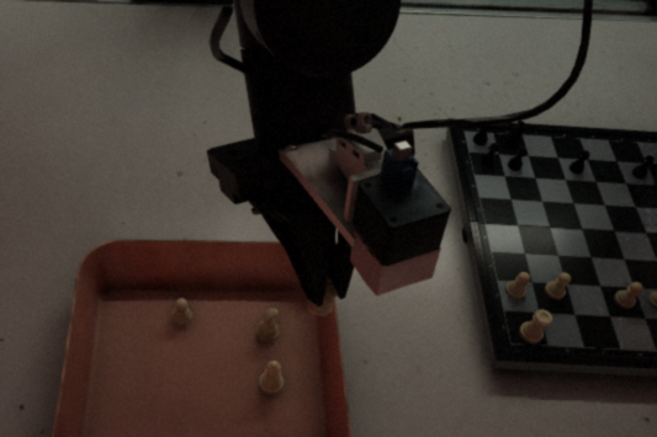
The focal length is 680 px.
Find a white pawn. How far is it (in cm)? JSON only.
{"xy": [621, 300], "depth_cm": 51.8}
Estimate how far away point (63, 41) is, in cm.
70.5
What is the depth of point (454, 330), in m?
0.524
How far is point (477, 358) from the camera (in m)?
0.510
